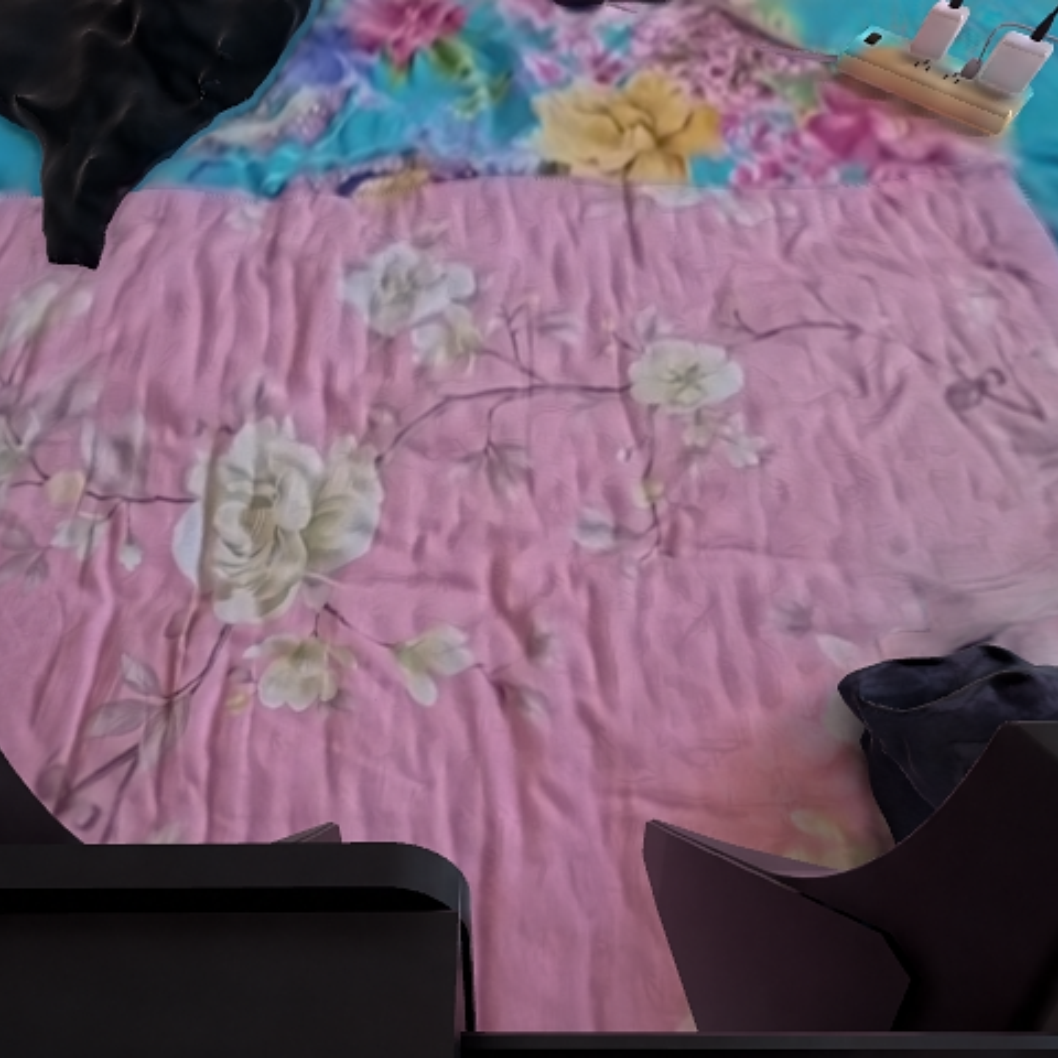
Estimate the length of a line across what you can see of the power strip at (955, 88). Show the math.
Physical size ≈ 18.2 cm
Endpoints: (846, 45), (1017, 113)
Size in pixels = sqrt((1017 - 846)^2 + (113 - 45)^2) = 184 px
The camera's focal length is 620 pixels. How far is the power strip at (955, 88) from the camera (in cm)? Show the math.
Depth = focal length * physical size / size in pixels = 620 * 18.2 / 184 = 61.3 cm
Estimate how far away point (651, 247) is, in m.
0.564
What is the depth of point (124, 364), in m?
0.505
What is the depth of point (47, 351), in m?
0.515
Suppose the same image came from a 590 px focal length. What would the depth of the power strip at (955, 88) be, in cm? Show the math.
Depth = focal length * physical size / size in pixels = 590 * 18.2 / 184 = 58.4 cm
